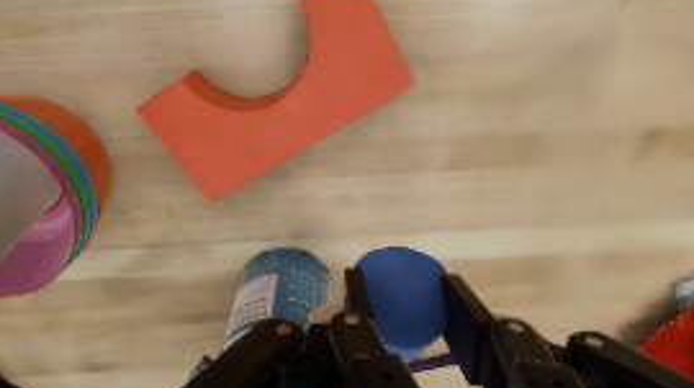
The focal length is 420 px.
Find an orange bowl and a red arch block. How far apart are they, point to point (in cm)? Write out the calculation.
Orange bowl: at (52, 119), depth ≈ 25.1 cm
Red arch block: at (361, 44), depth ≈ 23.7 cm
Offset in the image plane ≈ 18.6 cm
Depth offset = 25.1 - 23.7 = 1.4 cm
Total distance = √(offset in the image plane² + depth offset²) = √(18.6² + 1.4²) = 18.7 cm
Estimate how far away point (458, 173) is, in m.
0.311
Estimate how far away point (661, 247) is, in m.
0.341
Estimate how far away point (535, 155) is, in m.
0.306
